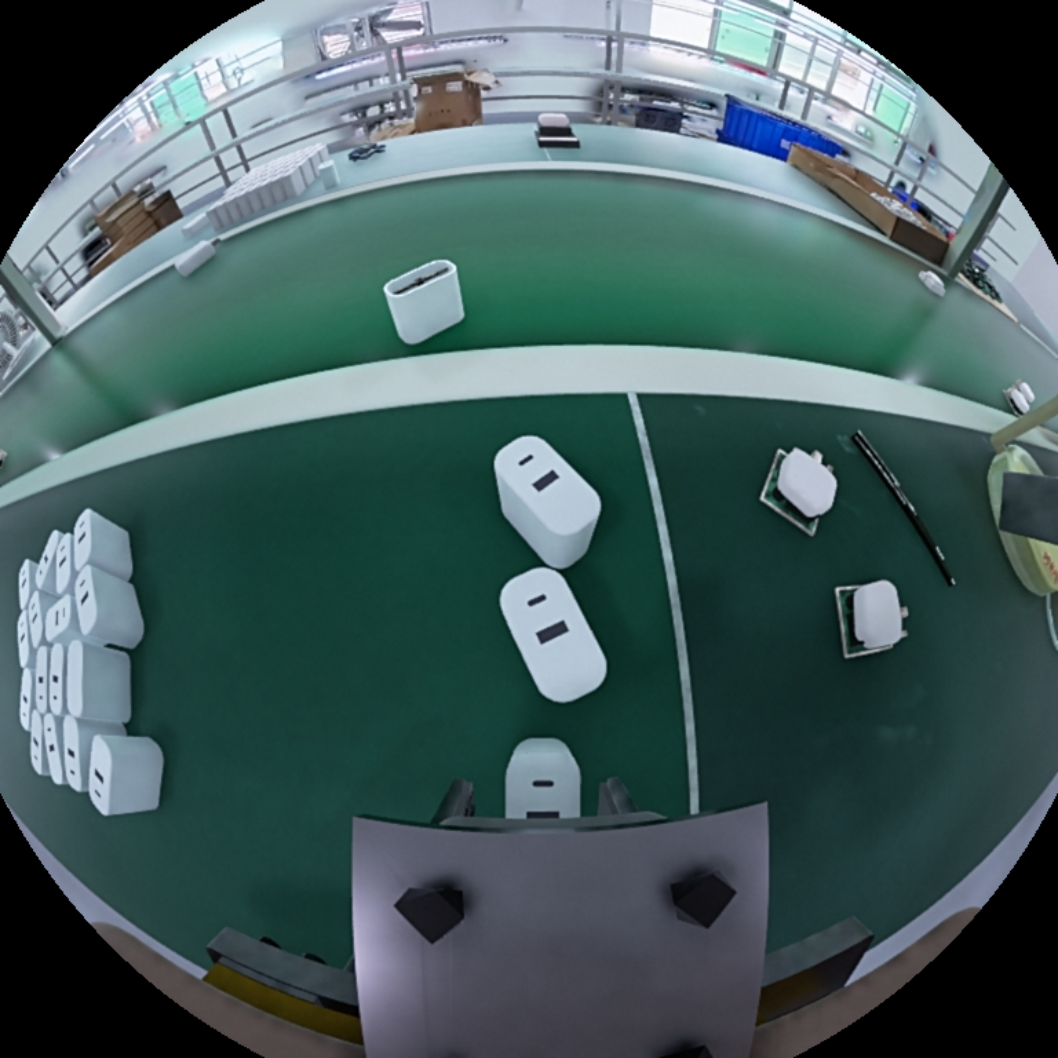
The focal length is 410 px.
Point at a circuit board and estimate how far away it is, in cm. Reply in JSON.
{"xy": [860, 621], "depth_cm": 15.3}
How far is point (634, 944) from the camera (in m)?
0.015
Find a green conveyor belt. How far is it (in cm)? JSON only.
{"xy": [681, 250], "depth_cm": 30.1}
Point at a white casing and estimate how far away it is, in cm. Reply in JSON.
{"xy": [95, 668], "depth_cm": 13.1}
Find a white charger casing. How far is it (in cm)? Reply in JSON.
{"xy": [550, 498], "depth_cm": 15.3}
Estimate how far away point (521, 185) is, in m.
0.368
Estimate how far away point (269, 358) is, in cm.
25.4
